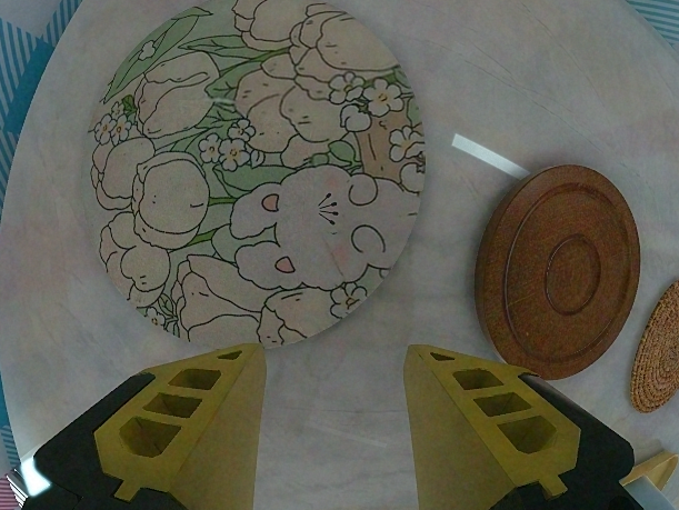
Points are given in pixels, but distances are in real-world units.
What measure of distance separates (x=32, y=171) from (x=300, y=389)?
219mm

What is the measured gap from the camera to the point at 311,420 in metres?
0.14

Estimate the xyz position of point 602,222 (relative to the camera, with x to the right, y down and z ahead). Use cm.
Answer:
(13.5, -1.6, 12.2)

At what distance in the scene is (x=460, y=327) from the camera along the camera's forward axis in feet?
0.45

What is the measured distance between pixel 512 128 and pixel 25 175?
0.30 metres

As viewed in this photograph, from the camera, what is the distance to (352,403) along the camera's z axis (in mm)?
142

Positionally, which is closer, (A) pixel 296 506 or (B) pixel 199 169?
(B) pixel 199 169

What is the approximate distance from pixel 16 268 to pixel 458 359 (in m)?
0.27

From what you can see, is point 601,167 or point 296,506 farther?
point 296,506

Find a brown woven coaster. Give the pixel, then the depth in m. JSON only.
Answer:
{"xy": [657, 365], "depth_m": 0.132}

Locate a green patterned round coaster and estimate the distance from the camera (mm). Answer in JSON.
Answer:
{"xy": [268, 162], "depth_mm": 129}

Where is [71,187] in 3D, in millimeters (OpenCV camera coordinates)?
(-155, -39, 133)

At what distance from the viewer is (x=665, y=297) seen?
5.08 inches

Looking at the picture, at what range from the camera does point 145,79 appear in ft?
0.41

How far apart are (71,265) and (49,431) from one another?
0.17 meters

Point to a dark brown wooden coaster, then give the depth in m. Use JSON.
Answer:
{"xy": [581, 280], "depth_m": 0.126}

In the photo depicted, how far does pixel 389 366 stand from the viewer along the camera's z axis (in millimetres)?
139

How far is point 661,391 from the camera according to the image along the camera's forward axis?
0.439 feet

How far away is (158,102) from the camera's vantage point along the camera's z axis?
126 millimetres
